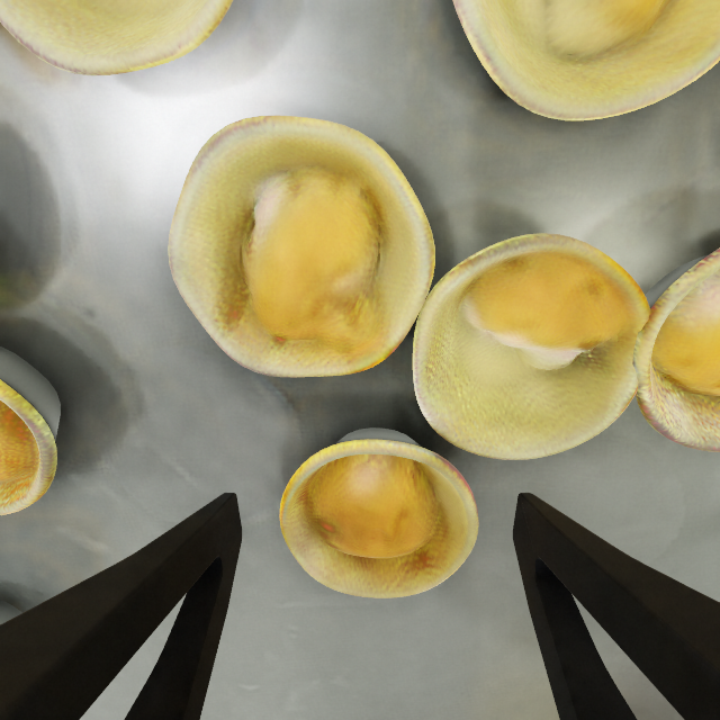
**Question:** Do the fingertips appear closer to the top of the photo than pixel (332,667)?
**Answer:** Yes.

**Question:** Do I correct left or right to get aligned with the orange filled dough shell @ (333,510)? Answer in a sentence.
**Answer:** Relative to the end effector, the orange filled dough shell @ (333,510) falls on the left.

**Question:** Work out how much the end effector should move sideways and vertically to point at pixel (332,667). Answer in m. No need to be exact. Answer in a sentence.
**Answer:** Getting the TCP in line with pixel (332,667) takes 0.02 metres to the left and 0.10 metres down.

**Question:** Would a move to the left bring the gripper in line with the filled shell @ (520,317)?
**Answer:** No.

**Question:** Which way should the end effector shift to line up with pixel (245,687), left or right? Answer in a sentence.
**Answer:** The lateral correction needed for pixel (245,687) is to the left.

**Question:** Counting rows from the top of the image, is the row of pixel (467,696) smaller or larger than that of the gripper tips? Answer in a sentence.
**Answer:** The row number is larger for pixel (467,696).

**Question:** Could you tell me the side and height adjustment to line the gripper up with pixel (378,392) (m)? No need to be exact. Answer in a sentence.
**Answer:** The end effector points straight at pixel (378,392) after shifting 0.00 metres to the right and 0.02 metres up.

